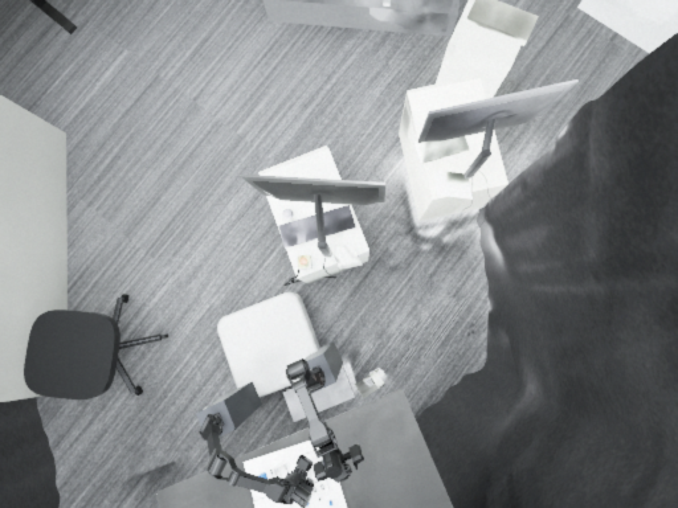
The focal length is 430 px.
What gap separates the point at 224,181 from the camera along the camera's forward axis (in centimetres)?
286.6

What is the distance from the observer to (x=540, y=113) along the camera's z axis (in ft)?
6.656

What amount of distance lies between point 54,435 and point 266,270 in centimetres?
168.9

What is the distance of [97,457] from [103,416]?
0.813 ft

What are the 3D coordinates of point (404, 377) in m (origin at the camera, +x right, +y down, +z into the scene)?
(0.403, 0.762, 2.640)

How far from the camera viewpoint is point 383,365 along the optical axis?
2.656 metres

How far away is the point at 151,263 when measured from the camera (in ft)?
9.253

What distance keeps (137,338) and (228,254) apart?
2.592 ft

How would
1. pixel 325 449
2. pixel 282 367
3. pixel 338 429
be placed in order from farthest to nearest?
pixel 282 367 → pixel 338 429 → pixel 325 449

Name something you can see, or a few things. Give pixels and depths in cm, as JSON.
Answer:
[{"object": "monitor", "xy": [433, 127], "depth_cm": 191.8}]

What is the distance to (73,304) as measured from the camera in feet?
9.229

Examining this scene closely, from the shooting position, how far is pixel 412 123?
232.4cm

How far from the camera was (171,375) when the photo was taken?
271.9cm

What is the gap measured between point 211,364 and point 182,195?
113.1cm

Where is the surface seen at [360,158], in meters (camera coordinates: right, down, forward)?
(0.144, -0.635, 2.837)

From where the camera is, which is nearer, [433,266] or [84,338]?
[84,338]

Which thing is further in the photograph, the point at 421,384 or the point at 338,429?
the point at 421,384

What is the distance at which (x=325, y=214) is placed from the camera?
7.375ft
